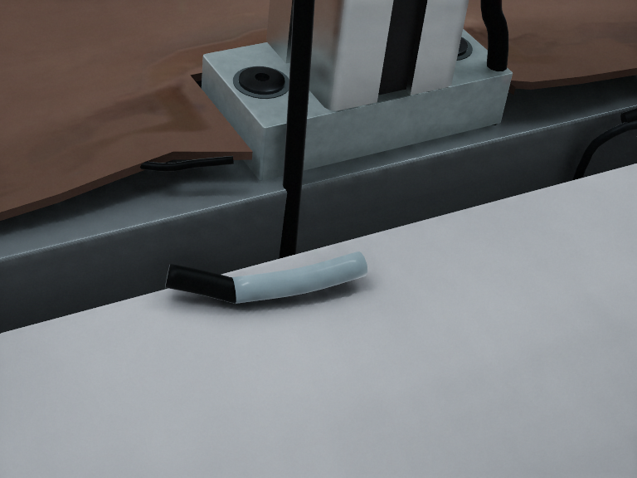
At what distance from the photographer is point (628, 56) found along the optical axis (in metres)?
0.367

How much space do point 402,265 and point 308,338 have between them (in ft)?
0.120

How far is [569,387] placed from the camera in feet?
0.897

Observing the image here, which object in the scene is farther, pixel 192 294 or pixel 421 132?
pixel 421 132

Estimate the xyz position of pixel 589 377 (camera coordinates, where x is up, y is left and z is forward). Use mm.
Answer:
(-32, -63, 277)

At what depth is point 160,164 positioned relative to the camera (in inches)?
11.82

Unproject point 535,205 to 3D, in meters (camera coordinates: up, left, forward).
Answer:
(0.009, -0.059, 0.325)

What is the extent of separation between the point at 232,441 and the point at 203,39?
141 mm

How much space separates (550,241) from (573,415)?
61mm

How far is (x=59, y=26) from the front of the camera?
35.4 centimetres

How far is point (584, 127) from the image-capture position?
358 millimetres

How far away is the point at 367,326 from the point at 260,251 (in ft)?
0.173

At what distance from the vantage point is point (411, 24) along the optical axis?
0.310 metres

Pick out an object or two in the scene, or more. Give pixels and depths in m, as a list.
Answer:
- thin black strip (163, 168): 0.300 m
- light blue black cylinder (235, 294): 0.278 m
- black cables (630, 120): 0.352 m

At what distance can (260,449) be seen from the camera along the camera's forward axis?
0.250 m

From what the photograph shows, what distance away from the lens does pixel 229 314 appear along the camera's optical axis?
28.0cm

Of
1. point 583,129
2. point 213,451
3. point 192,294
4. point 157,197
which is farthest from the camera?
point 583,129

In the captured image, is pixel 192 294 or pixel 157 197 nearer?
pixel 192 294
